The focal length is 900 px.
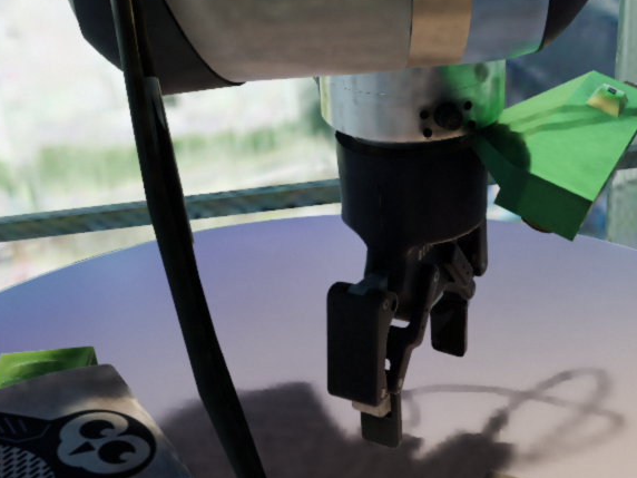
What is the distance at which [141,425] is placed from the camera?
1.087 feet

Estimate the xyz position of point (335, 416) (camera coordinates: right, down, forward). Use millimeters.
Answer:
(13, 138, 700)

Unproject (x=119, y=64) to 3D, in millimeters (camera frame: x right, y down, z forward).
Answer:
(-65, -57, 299)

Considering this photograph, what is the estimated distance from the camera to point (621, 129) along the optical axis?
409 mm

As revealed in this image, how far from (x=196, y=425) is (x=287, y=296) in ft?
0.662

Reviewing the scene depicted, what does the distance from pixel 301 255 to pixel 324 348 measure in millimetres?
182

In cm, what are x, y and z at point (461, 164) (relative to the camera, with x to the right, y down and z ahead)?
(6.6, -3.4, 41.5)

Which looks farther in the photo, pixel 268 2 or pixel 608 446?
pixel 608 446

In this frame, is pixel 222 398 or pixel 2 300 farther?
pixel 2 300

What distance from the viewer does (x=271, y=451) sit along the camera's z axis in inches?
26.34

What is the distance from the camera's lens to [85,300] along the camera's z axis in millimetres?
905

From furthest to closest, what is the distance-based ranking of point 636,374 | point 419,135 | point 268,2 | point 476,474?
1. point 636,374
2. point 476,474
3. point 419,135
4. point 268,2

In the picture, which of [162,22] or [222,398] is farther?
[162,22]

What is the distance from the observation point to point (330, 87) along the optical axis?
0.410 meters

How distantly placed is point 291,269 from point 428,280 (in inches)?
19.01

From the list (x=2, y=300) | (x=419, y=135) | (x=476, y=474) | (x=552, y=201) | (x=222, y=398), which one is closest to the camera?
(x=222, y=398)

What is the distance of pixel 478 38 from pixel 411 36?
0.023 m

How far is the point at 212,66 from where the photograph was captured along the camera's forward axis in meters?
0.299

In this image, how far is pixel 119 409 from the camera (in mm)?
339

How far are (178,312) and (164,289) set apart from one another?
71.7 cm

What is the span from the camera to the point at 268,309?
0.857 metres

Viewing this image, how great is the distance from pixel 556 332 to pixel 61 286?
49.5cm

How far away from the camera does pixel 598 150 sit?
0.386 m
